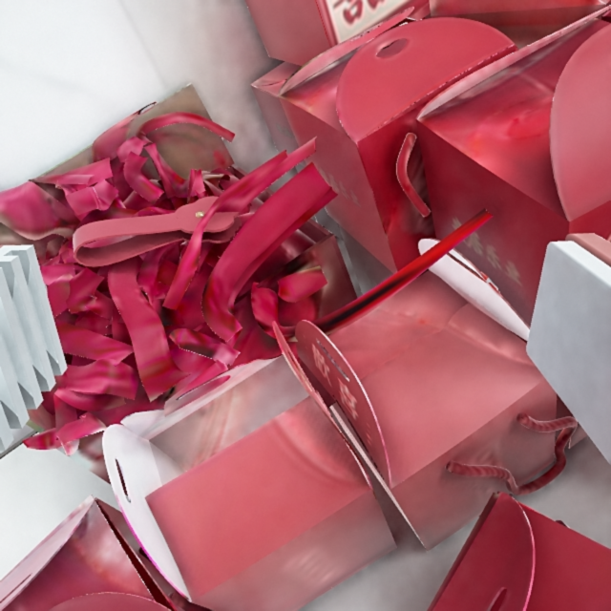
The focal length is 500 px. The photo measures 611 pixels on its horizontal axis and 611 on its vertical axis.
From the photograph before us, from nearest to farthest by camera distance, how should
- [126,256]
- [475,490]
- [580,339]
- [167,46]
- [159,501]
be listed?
1. [580,339]
2. [159,501]
3. [475,490]
4. [126,256]
5. [167,46]

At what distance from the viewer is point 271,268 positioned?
31.2 centimetres

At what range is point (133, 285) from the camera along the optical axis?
11.23 inches

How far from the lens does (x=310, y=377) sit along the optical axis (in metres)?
0.257

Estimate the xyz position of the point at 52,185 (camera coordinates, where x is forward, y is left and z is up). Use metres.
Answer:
(0.343, 0.173, 0.082)

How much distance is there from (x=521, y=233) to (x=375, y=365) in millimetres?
95

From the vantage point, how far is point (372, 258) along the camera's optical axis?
1.042 ft

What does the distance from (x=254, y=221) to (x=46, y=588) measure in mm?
201

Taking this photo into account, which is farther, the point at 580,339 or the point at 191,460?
the point at 191,460

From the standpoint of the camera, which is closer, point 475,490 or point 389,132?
point 389,132

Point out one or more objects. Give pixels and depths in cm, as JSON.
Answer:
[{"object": "red strap", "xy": [146, 237], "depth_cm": 28.9}, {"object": "pink open box", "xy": [277, 508], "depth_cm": 21.1}]

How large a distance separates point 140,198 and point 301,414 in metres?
0.234

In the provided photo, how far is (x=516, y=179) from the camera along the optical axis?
17.2cm

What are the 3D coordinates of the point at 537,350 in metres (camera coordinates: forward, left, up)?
(0.073, -0.034, -0.007)

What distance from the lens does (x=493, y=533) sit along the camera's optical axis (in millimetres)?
178

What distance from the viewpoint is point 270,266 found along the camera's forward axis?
12.28 inches

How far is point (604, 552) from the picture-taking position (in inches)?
6.77

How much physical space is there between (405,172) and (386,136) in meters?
0.019
